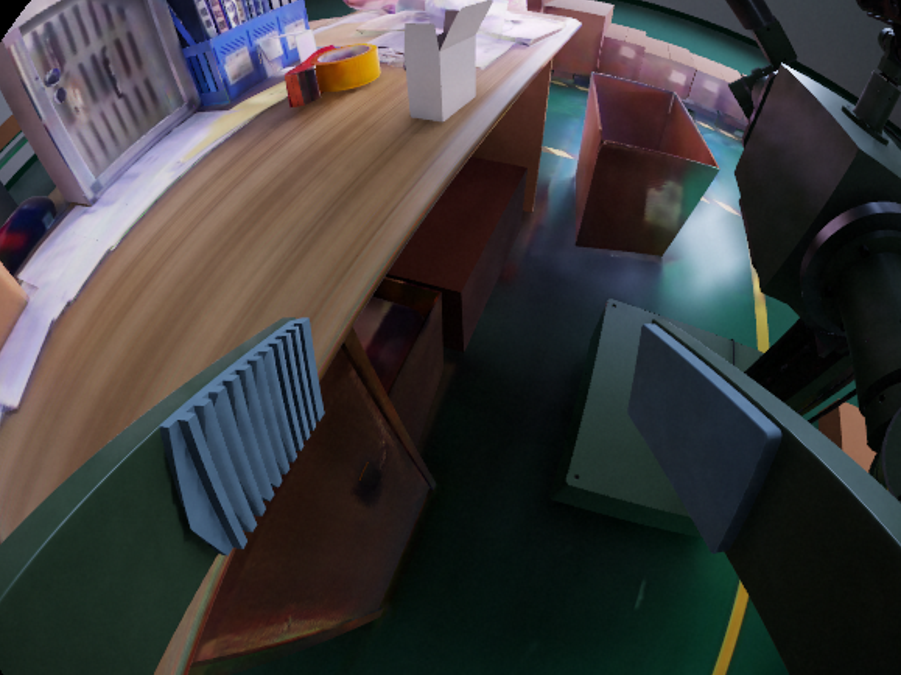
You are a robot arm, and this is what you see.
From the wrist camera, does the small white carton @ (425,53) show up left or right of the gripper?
left
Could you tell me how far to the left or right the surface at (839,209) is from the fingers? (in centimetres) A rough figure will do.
right: 33cm
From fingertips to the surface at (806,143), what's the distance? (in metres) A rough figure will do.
roughly 0.45m
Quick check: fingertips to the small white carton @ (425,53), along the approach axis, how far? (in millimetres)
roughly 380mm
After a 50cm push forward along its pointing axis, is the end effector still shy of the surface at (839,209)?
no
